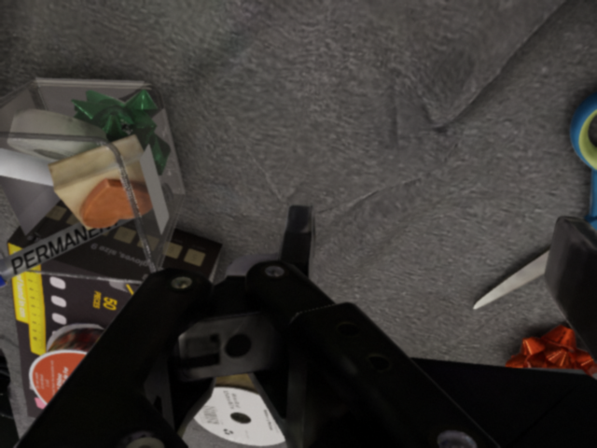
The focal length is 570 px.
[request] How far away from the viewer does the grey marker at (49, 243) sit? Report lengths in centimetres. Answer in JSON.
[reply] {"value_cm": 34.7}
[request] How far away from the viewer does the transparent container at (131, 121) sit? Report lengths in centimetres. Answer in JSON.
[reply] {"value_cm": 29.5}
[request] How far away from the viewer does the point at (56, 37) sit? Report lengths in centimetres. Answer in JSON.
[reply] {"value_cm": 33.2}
[request] How far away from the viewer does the point at (539, 62) sit? Report lengths in centimetres. Answer in JSON.
[reply] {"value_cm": 28.4}
[request] How far away from the viewer does the point at (522, 281) sit? Report lengths in centimetres. Answer in JSON.
[reply] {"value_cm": 37.5}
[request] How far away from the viewer does the point at (24, 277) sit? Report lengths in centimetres. Answer in JSON.
[reply] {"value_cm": 39.1}
[request] If I'm looking through this camera, how far away is the point at (448, 393)? Report lengths in centimetres. Answer in JSON.
[reply] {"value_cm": 9.1}
